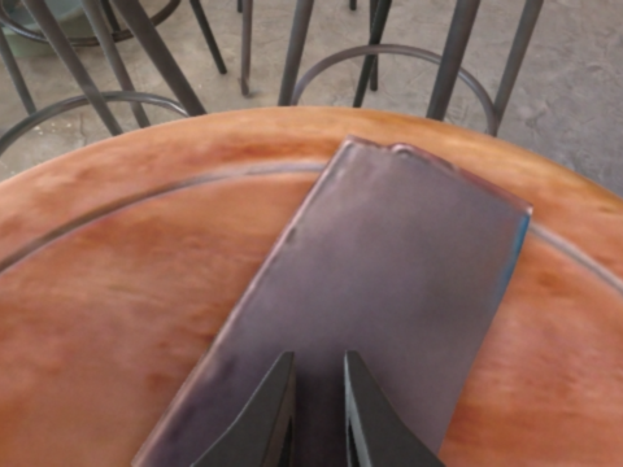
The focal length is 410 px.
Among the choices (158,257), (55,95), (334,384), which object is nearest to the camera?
(334,384)

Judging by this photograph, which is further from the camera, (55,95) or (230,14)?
(230,14)

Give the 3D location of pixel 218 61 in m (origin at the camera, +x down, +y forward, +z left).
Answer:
(-0.493, 1.184, 0.265)

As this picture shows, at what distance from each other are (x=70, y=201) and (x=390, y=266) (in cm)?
10.5

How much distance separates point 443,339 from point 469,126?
119.5 centimetres

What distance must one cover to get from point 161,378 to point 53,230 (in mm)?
59

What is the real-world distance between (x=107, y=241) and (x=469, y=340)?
11.3 cm

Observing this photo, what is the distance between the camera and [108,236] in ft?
0.429

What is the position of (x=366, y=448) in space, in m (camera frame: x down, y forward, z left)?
(0.034, 0.064, -0.009)

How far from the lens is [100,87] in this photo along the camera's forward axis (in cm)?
118.6

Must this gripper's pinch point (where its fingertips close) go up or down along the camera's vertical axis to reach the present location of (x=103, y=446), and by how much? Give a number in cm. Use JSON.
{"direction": "down", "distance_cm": 1.9}

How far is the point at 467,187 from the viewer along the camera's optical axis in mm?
131

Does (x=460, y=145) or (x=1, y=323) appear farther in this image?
(x=460, y=145)

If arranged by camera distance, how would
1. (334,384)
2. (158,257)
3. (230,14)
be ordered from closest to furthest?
1. (334,384)
2. (158,257)
3. (230,14)

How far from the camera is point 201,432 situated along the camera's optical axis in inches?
4.08

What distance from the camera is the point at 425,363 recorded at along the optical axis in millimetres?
110

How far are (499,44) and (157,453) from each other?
157.7 cm

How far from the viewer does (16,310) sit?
0.393 ft

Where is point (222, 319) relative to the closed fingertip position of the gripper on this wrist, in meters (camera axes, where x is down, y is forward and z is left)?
(-0.010, 0.014, 0.028)

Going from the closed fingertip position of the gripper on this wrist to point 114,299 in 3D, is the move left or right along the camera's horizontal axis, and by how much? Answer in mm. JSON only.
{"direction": "left", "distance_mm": 60}

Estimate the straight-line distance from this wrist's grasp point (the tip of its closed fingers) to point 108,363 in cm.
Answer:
5.9

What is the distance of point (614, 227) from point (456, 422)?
8.4 cm

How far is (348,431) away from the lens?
9.4 cm

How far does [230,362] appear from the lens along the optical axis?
0.113m

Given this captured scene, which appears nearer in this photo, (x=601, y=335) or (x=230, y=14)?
(x=601, y=335)

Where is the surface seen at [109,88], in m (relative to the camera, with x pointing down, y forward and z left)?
(-0.411, 1.185, 0.572)

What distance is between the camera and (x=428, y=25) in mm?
1381
